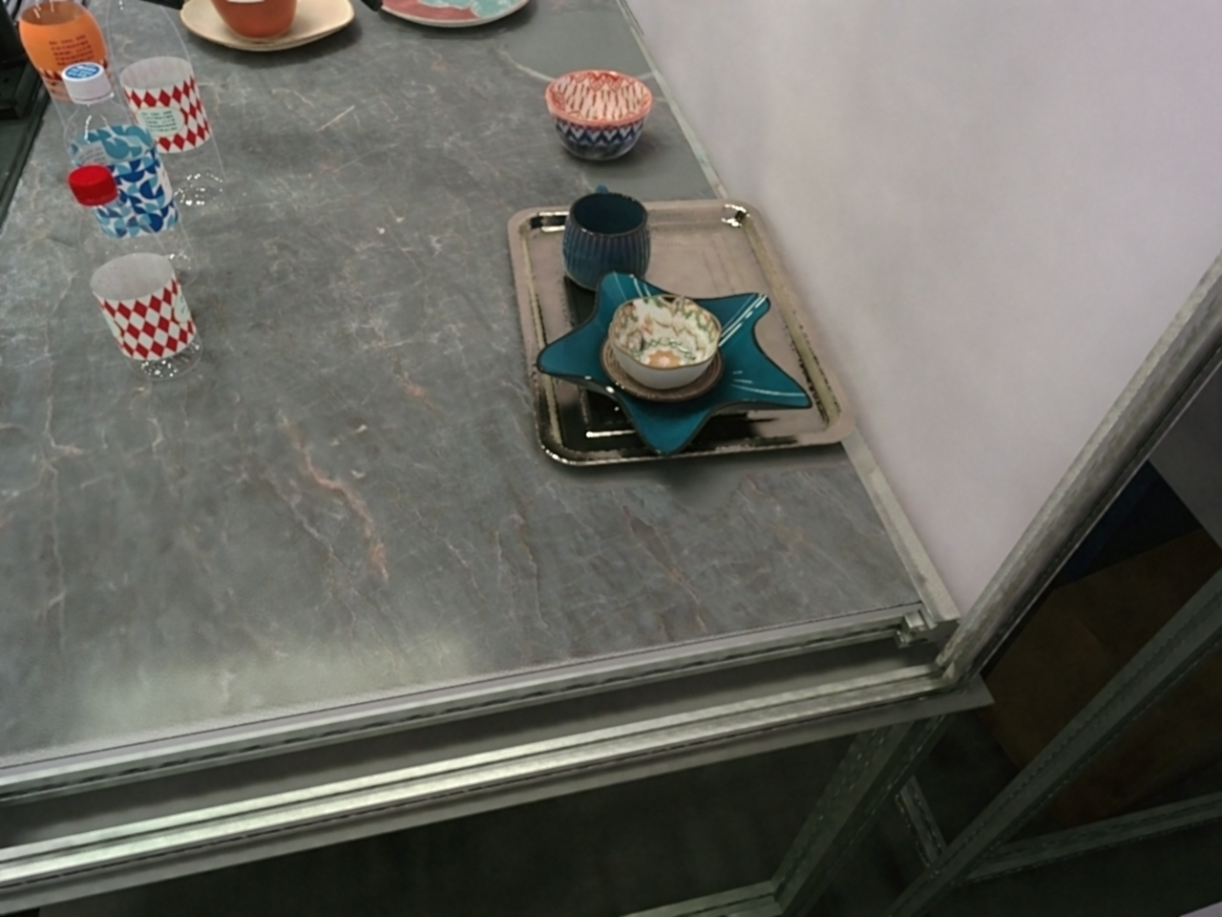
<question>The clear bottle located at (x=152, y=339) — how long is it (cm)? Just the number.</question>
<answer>15.4</answer>
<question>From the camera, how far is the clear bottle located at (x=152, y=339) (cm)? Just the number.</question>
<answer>70.3</answer>
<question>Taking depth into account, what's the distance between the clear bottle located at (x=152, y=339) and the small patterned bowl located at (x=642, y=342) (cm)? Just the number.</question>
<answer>39.0</answer>
